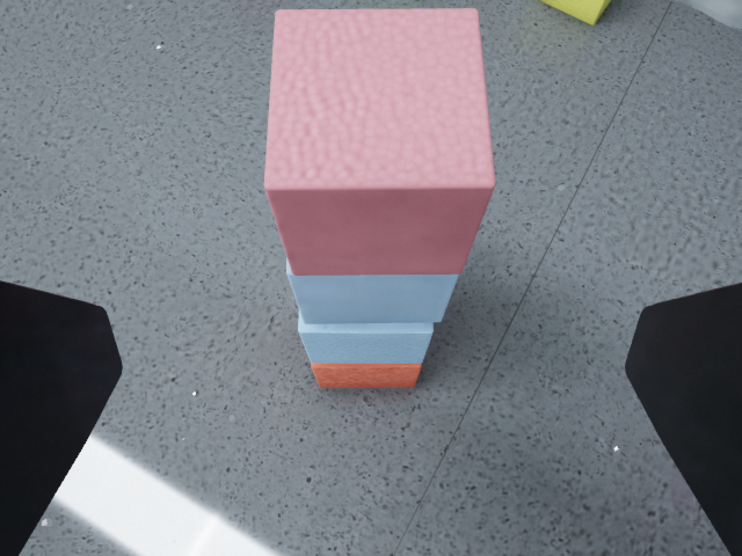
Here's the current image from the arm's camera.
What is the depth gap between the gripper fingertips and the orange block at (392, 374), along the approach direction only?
16.3 cm
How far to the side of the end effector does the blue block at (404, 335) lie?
right 1.3 cm
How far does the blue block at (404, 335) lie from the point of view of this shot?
24.4 cm
